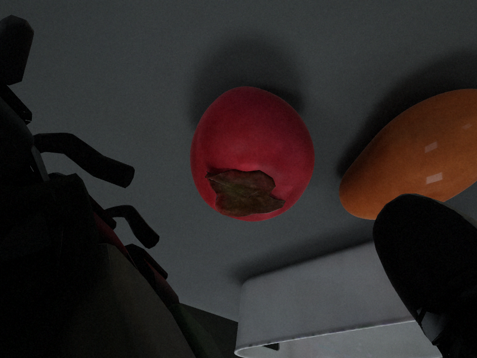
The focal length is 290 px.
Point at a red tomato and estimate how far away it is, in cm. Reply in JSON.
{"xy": [261, 134], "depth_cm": 15.0}
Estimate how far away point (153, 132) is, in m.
0.222
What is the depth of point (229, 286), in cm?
45.2
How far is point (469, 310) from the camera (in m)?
0.071
